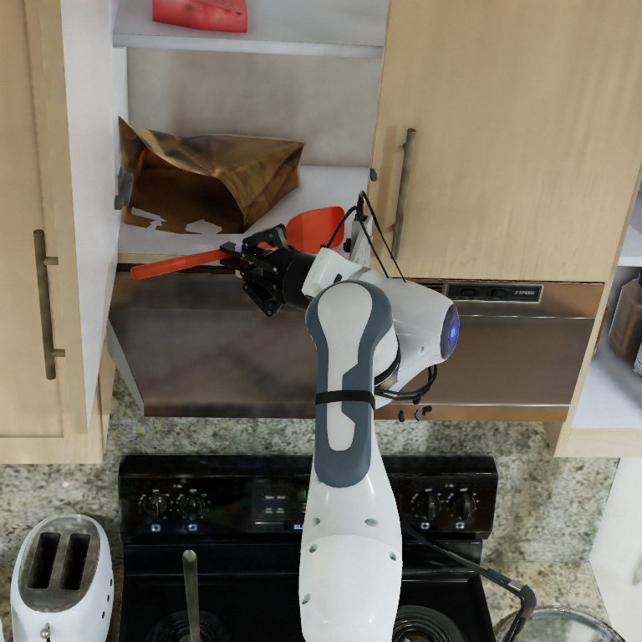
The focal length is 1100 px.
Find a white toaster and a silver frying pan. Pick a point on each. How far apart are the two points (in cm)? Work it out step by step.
White toaster: at (82, 586), depth: about 208.2 cm
Silver frying pan: at (194, 611), depth: about 213.6 cm
Offset in the image plane: about 21.4 cm
Depth offset = 213.6 - 208.2 = 5.4 cm
Distance = sqrt(offset in the image plane^2 + depth offset^2) = sqrt(21.4^2 + 5.4^2) = 22.1 cm
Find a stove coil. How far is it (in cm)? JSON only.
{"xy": [450, 639], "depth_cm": 219.7}
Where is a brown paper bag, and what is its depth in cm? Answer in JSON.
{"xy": [188, 181], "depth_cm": 177.5}
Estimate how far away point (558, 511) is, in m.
2.376
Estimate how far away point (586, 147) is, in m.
1.518
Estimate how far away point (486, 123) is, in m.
1.486
